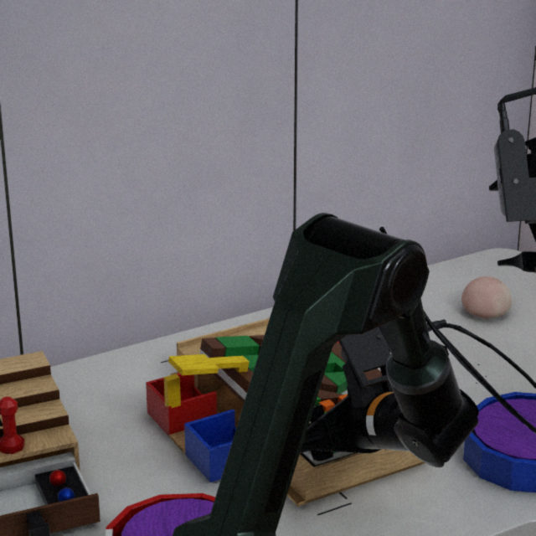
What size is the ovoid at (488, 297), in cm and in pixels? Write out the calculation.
True size ~ 6.8 cm
Edge pixels: (461, 297), (511, 297)
Size in pixels = 511 - 461 = 50 px
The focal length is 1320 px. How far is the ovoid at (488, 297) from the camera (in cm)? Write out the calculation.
Depth = focal length * true size / size in pixels = 1320 * 6.8 / 50 = 179.5 cm
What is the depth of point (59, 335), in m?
1.723
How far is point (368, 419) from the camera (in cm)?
129.6
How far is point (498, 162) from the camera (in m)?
1.402
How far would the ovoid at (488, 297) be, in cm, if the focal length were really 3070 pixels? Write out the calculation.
Depth = focal length * true size / size in pixels = 3070 * 6.8 / 50 = 417.5 cm
